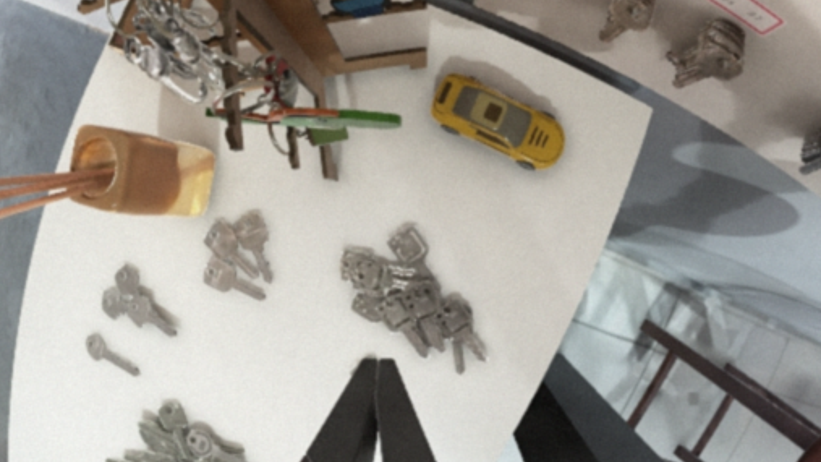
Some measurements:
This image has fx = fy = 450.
1. How far forward along the gripper's pointing direction does the reed diffuser bottle seen at column 149, row 167 sit relative to the gripper's fingertips?
[a] 11.0 cm
[b] 2.4 cm
[c] 5.2 cm
a
2. How far forward along the gripper's pointing direction does the silver keychains seen at column 167, row 28 sit relative to the gripper's fingertips?
[a] 12.1 cm
[b] 8.4 cm
b
3. How far forward along the gripper's pointing direction does the point at column 302, row 303 sit relative to the gripper's fingertips?
[a] 6.1 cm
[b] 12.8 cm
b
4. Sideways distance, fingertips to the silver keychains seen at column 167, row 28?
[a] left by 8.4 cm
[b] right by 8.4 cm
a
5. Tell me whether the hand should shift up or down, as the wrist camera sees it, to point at the silver keychains seen at column 167, row 28.
[a] up
[b] down
a
6. how far left-right is the reed diffuser bottle seen at column 149, row 167 relative to the hand
[a] left by 12.7 cm
[b] right by 12.7 cm
a
7. how much left or right till im lined up with the point at column 302, row 303
[a] right by 6.2 cm
[b] left by 6.2 cm
b
